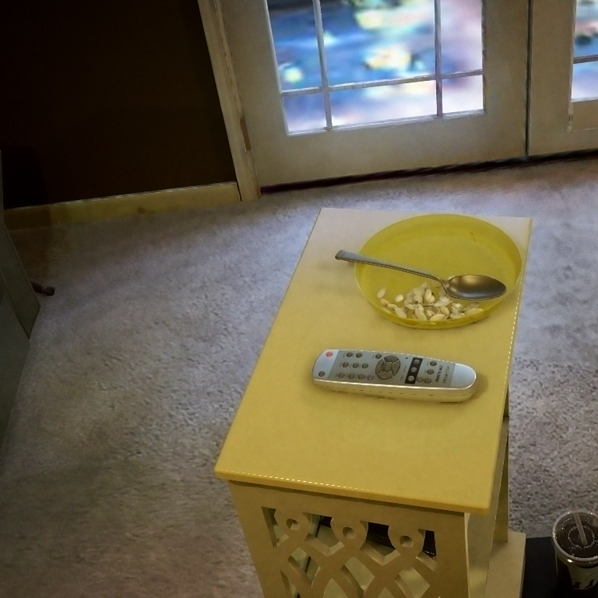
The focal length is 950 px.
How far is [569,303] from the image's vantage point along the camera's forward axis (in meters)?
2.60

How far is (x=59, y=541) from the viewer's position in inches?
88.98

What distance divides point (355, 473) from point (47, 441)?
1792 millimetres

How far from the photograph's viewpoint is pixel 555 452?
224.5cm

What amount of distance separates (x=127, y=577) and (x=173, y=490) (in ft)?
0.81

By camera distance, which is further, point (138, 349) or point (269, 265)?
point (269, 265)

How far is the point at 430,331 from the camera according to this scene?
1.00 meters

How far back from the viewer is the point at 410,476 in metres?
0.86

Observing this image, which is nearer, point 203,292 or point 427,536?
point 427,536

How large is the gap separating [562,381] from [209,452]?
91.5cm

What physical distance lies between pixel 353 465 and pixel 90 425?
1759mm

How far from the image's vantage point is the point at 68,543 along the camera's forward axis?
225.3cm

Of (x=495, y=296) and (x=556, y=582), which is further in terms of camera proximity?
(x=556, y=582)

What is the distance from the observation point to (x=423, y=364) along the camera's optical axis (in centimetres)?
93.3

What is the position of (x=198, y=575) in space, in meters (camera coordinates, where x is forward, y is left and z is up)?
(2.137, 0.226, -0.624)

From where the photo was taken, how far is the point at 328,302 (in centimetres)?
105.6

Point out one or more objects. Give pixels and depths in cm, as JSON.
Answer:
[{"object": "small white ovals", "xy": [416, 291], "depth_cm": 103.4}, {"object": "metal utensil", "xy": [478, 285], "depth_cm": 103.0}]

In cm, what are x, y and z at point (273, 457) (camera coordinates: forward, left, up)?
(90.4, 2.4, -15.2)
